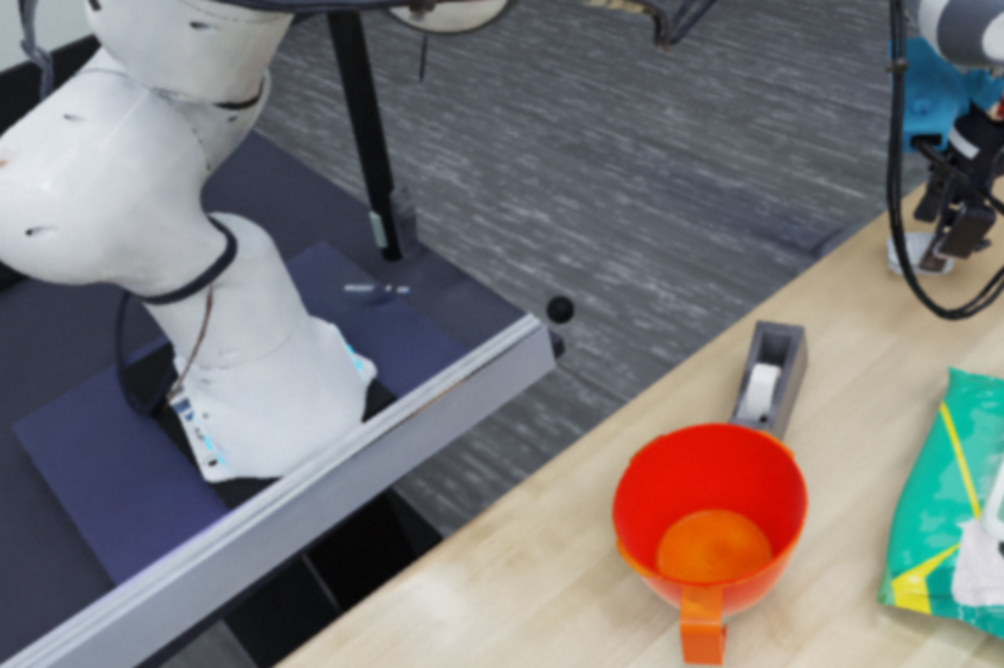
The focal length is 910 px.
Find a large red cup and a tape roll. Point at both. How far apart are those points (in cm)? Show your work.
Large red cup: at (737, 537), depth ~ 69.9 cm
Tape roll: at (759, 394), depth ~ 73.1 cm
Offset across the image ~ 11.0 cm
Depth offset = 73.1 - 69.9 = 3.2 cm
Distance = sqrt(offset across the image**2 + depth offset**2) = sqrt(11.0**2 + 3.2**2) = 11.5 cm
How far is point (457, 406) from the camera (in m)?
0.900
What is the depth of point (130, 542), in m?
0.812
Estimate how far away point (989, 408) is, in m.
0.725
